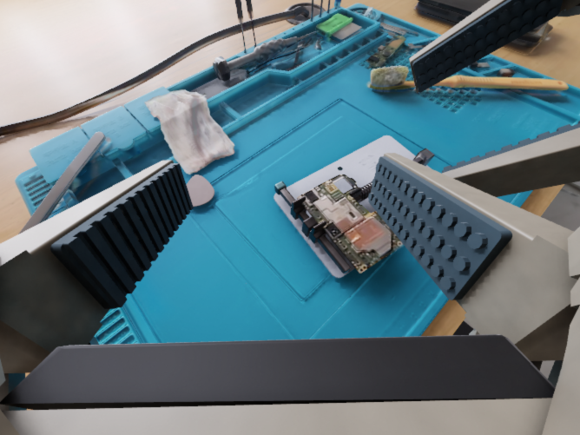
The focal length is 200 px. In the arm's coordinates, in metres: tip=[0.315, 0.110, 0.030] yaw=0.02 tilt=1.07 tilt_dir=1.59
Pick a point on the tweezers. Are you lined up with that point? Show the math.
Tweezers: at (75, 164)
Going straight down, the gripper lands at: (280, 231)
Gap right in the picture ≈ -0.157 m
Gap up in the picture ≈ 0.054 m
Picture right, in the arm's axes = (cos(yaw), sin(yaw)) = (cos(0.02), sin(0.02)) = (1.000, 0.020)
Picture up, in the arm's axes = (-sin(yaw), cos(yaw)) = (-0.020, 1.000)
Move = gap right × picture right + gap up × picture up = -0.157 × (1.000, 0.020) + 0.054 × (-0.020, 1.000) = (-0.158, 0.051) m
Goal = tip + move = (0.315, 0.110) + (-0.158, 0.051) = (0.157, 0.161) m
Length of the move = √((-0.158)² + 0.051²) = 0.166 m
Lined up (within 0.02 m)? 0.166 ≥ 0.02, so no
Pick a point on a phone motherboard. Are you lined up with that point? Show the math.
Phone motherboard: at (331, 205)
Going straight down, the gripper lands at: (280, 231)
Gap right in the picture ≈ 0.033 m
Gap up in the picture ≈ 0.007 m
Picture right, in the arm's axes = (cos(yaw), sin(yaw)) = (cos(0.02), sin(0.02)) = (1.000, 0.020)
Picture up, in the arm's axes = (-sin(yaw), cos(yaw)) = (-0.020, 1.000)
Move = gap right × picture right + gap up × picture up = 0.033 × (1.000, 0.020) + 0.007 × (-0.020, 1.000) = (0.033, 0.008) m
Goal = tip + move = (0.315, 0.110) + (0.033, 0.008) = (0.348, 0.118) m
Length of the move = √(0.033² + 0.008²) = 0.034 m
Lined up (within 0.02 m)? 0.034 ≥ 0.02, so no
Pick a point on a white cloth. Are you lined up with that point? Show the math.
White cloth: at (192, 146)
Going straight down, the gripper lands at: (280, 231)
Gap right in the picture ≈ -0.074 m
Gap up in the picture ≈ 0.082 m
Picture right, in the arm's axes = (cos(yaw), sin(yaw)) = (cos(0.02), sin(0.02)) = (1.000, 0.020)
Picture up, in the arm's axes = (-sin(yaw), cos(yaw)) = (-0.020, 1.000)
Move = gap right × picture right + gap up × picture up = -0.074 × (1.000, 0.020) + 0.082 × (-0.020, 1.000) = (-0.076, 0.081) m
Goal = tip + move = (0.315, 0.110) + (-0.076, 0.081) = (0.239, 0.191) m
Length of the move = √((-0.076)² + 0.081²) = 0.111 m
Lined up (within 0.02 m)? 0.111 ≥ 0.02, so no
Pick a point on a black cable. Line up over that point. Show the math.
Black cable: at (82, 104)
Going straight down, the gripper lands at: (280, 231)
Gap right in the picture ≈ -0.194 m
Gap up in the picture ≈ 0.145 m
Picture right, in the arm's axes = (cos(yaw), sin(yaw)) = (cos(0.02), sin(0.02)) = (1.000, 0.020)
Picture up, in the arm's axes = (-sin(yaw), cos(yaw)) = (-0.020, 1.000)
Move = gap right × picture right + gap up × picture up = -0.194 × (1.000, 0.020) + 0.145 × (-0.020, 1.000) = (-0.197, 0.141) m
Goal = tip + move = (0.315, 0.110) + (-0.197, 0.141) = (0.118, 0.251) m
Length of the move = √((-0.197)² + 0.141²) = 0.242 m
Lined up before the move (within 0.02 m)? 0.242 ≥ 0.02, so no
